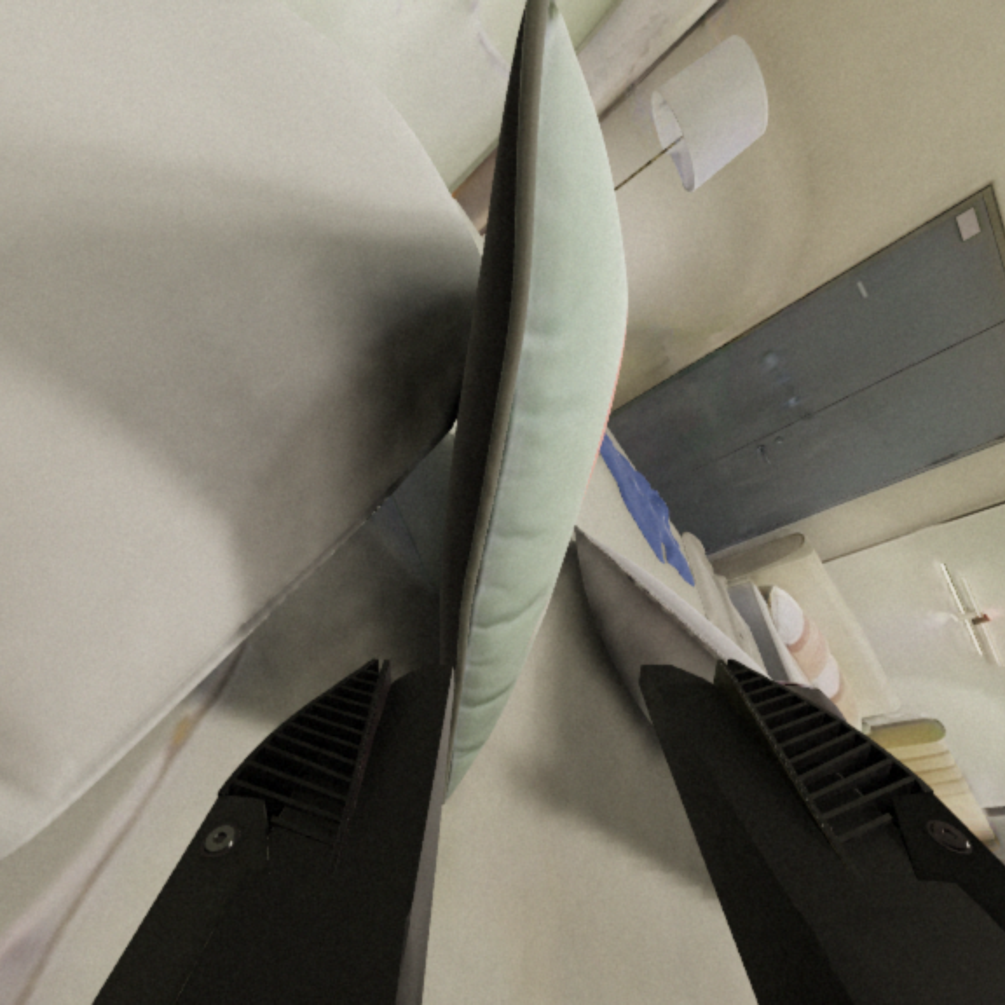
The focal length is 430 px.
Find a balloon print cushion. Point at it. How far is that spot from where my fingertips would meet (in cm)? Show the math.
Where the fingertips would meet: at (545, 662), depth ~ 13.4 cm
Balloon print cushion: at (501, 519), depth ~ 19.0 cm
Forward = object depth - fingertip depth = 19.0 - 13.4 = 5.6 cm
Right of the fingertips ~ -1.2 cm
Down from the fingertips ~ -4.2 cm
Total distance = sqrt(forward**2 + right**2 + down**2) = sqrt(5.6**2 + (-1.2)**2 + (-4.2)**2) = 7.1 cm
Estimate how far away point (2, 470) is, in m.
0.125
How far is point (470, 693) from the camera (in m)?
0.270
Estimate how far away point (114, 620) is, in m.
0.146
